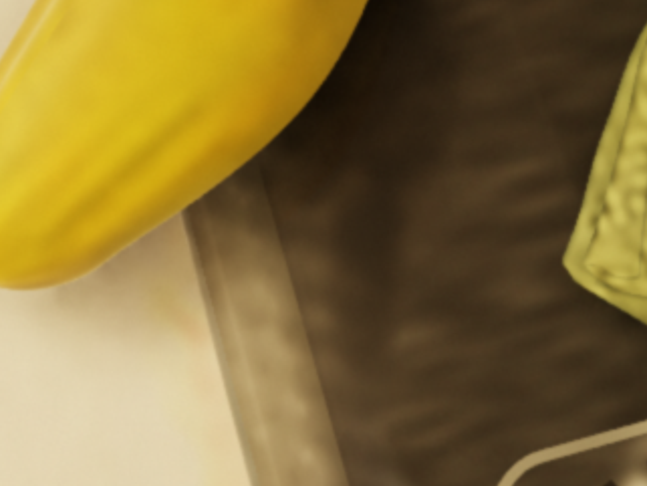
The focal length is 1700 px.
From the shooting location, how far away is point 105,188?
0.15 m

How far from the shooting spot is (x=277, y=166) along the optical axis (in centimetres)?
16.5

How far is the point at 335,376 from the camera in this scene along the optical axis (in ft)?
0.52

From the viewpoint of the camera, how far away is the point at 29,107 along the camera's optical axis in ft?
0.47

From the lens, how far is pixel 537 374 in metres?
0.16

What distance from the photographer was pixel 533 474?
0.16 meters

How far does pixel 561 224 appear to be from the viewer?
163mm

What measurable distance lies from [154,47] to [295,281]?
0.03 m

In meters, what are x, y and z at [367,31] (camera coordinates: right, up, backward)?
(0.004, 0.021, -0.169)

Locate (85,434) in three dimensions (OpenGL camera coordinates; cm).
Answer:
(-2.3, -1.8, -16.3)

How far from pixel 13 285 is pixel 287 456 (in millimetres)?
30

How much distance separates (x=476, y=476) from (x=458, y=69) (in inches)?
1.56

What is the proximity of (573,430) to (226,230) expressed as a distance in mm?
37

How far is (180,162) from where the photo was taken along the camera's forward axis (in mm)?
148

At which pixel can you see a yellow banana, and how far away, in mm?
(224, 25), 144 mm
